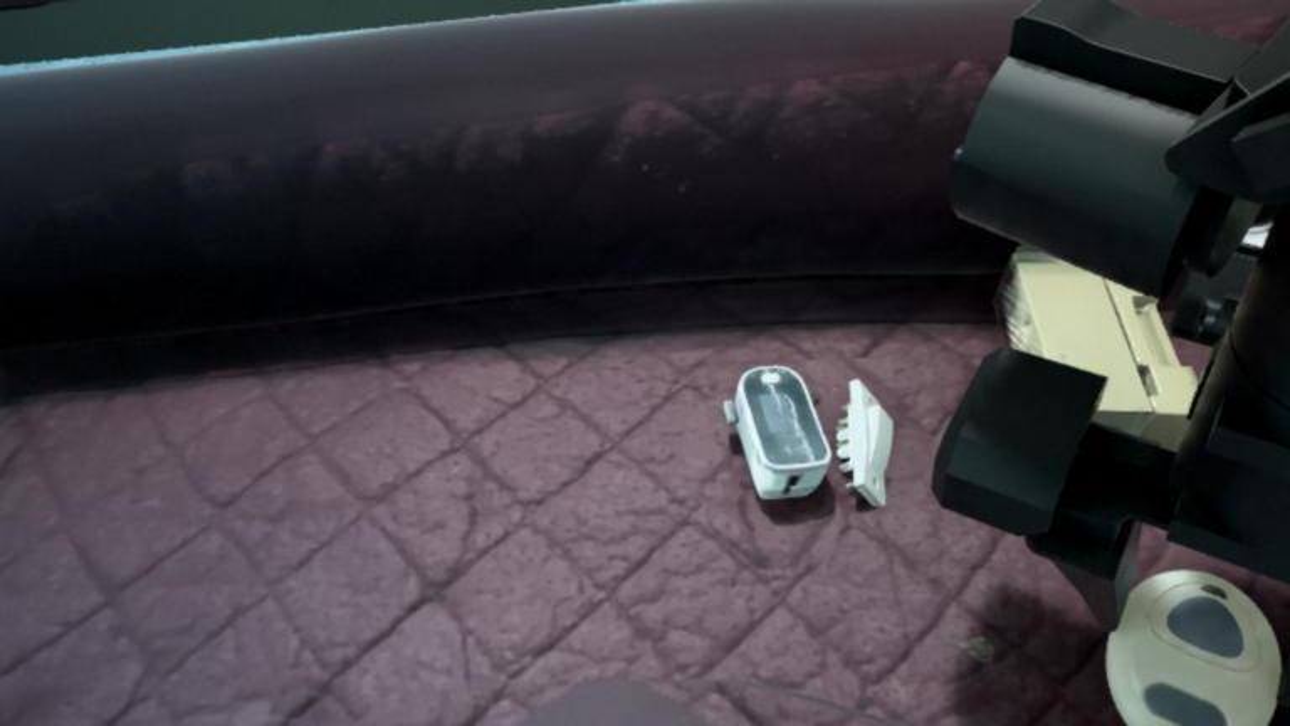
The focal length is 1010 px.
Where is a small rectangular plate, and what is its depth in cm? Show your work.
Location: (862, 420)
Edges: (838, 442), (893, 442)
Span in pixels = 893 − 838 = 55 px
Physical span ≈ 2.5 cm
Depth = focal length × physical span / span in pixels = 1010 × 2.5 / 55 = 45.9 cm
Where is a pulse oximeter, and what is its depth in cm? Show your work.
Location: (780, 427)
Edges: (753, 370), (802, 495)
Span in pixels = √((802 − 753)² + (495 − 370)²) = 134 px
Physical span ≈ 6.0 cm
Depth = focal length × physical span / span in pixels = 1010 × 6.0 / 134 = 45.2 cm
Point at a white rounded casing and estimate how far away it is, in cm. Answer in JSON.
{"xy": [1190, 617], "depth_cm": 36.2}
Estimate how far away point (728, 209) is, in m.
0.477
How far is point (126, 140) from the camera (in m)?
0.476
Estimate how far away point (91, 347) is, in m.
0.544
